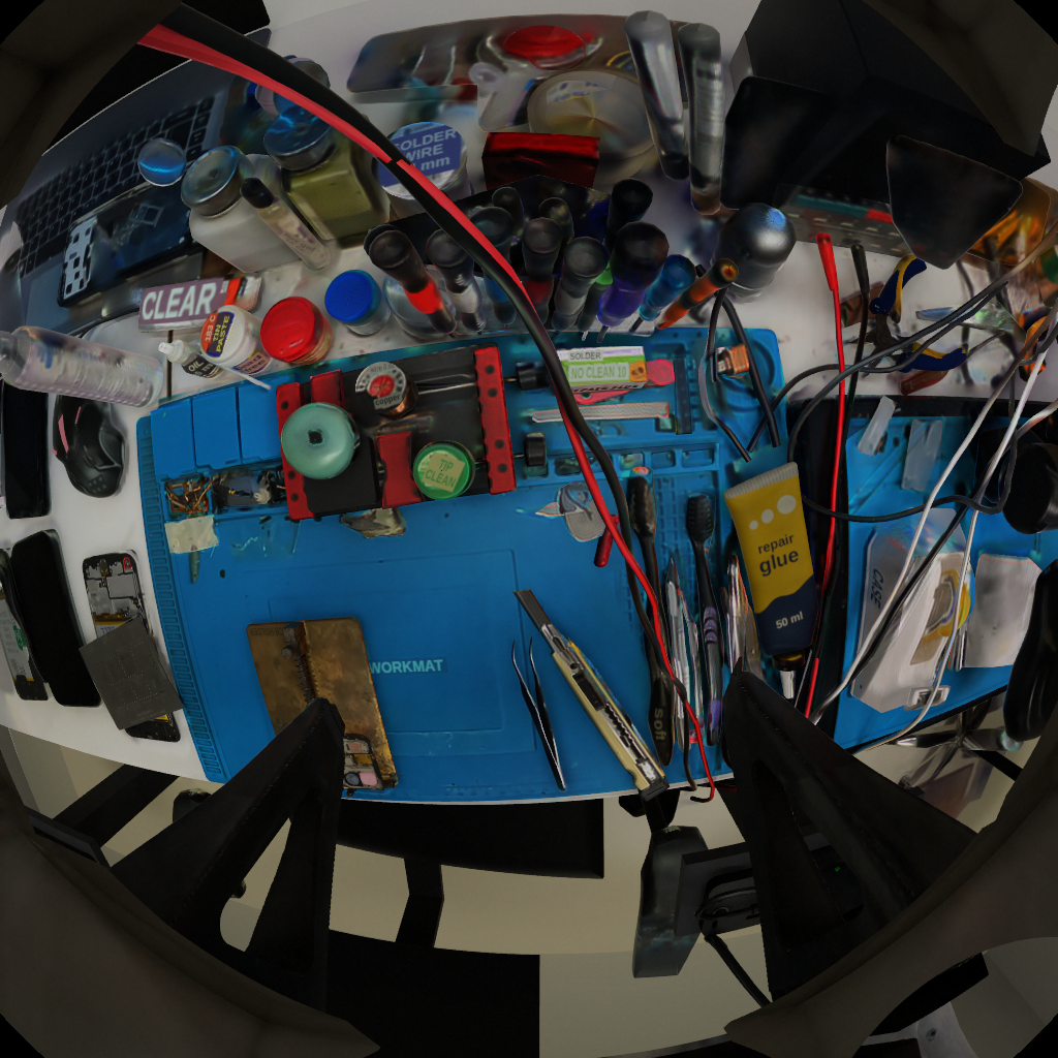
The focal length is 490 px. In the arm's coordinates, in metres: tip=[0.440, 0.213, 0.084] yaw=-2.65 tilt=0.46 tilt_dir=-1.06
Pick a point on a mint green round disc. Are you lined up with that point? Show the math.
Mint green round disc: at (322, 456)
Going straight down, the gripper lands at: (535, 563)
Gap right in the picture ≈ -0.109 m
Gap up in the picture ≈ 0.066 m
Picture right, in the arm's axes = (cos(yaw), sin(yaw)) = (cos(-2.65), sin(-2.65)) = (-0.882, -0.472)
Picture up, in the arm's axes = (-sin(yaw), cos(yaw)) = (0.472, -0.882)
Move = gap right × picture right + gap up × picture up = -0.109 × (-0.882, -0.472) + 0.066 × (0.472, -0.882) = (0.127, -0.007) m
Target = tip + move = (0.440, 0.213) + (0.127, -0.007) = (0.567, 0.206) m
Length of the move = √(0.127² + (-0.007)²) = 0.127 m
Lined up (within 0.02 m)? 0.127 ≥ 0.02, so no
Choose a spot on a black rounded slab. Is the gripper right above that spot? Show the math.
Black rounded slab: at (45, 561)
Going straight down, the gripper lands at: (535, 563)
Gap right in the picture ≈ -0.414 m
Gap up in the picture ≈ 0.013 m
Picture right, in the arm's axes = (cos(yaw), sin(yaw)) = (cos(-2.65), sin(-2.65)) = (-0.882, -0.472)
Picture up, in the arm's axes = (-sin(yaw), cos(yaw)) = (0.472, -0.882)
Move = gap right × picture right + gap up × picture up = -0.414 × (-0.882, -0.472) + 0.013 × (0.472, -0.882) = (0.371, 0.184) m
Target = tip + move = (0.440, 0.213) + (0.371, 0.184) = (0.811, 0.397) m
Length of the move = √(0.371² + 0.184²) = 0.414 m
Lined up (within 0.02 m)? 0.414 ≥ 0.02, so no
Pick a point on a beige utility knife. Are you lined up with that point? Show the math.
Beige utility knife: at (595, 698)
Going straight down, the gripper lands at: (535, 563)
Gap right in the picture ≈ 0.031 m
Gap up in the picture ≈ -0.081 m
Picture right, in the arm's axes = (cos(yaw), sin(yaw)) = (cos(-2.65), sin(-2.65)) = (-0.882, -0.472)
Picture up, in the arm's axes = (-sin(yaw), cos(yaw)) = (0.472, -0.882)
Move = gap right × picture right + gap up × picture up = 0.031 × (-0.882, -0.472) + (-0.081) × (0.472, -0.882) = (-0.066, 0.057) m
Target = tip + move = (0.440, 0.213) + (-0.066, 0.057) = (0.374, 0.270) m
Length of the move = √((-0.066)² + 0.057²) = 0.087 m
Lined up (within 0.02 m)? 0.087 ≥ 0.02, so no
